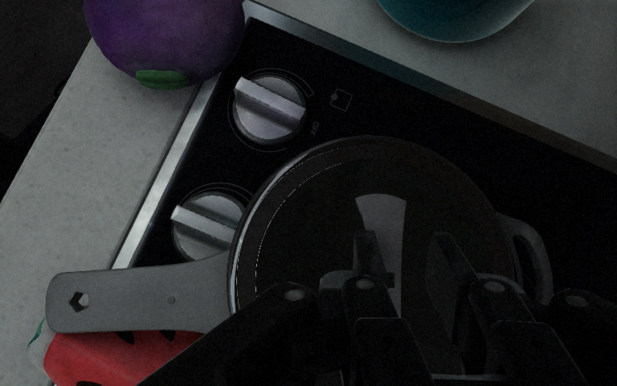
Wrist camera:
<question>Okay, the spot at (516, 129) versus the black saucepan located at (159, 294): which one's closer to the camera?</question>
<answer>The black saucepan located at (159, 294)</answer>
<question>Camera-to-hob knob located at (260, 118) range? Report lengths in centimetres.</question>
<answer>27 cm</answer>
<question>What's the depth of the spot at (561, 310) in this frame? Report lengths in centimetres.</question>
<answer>12 cm</answer>
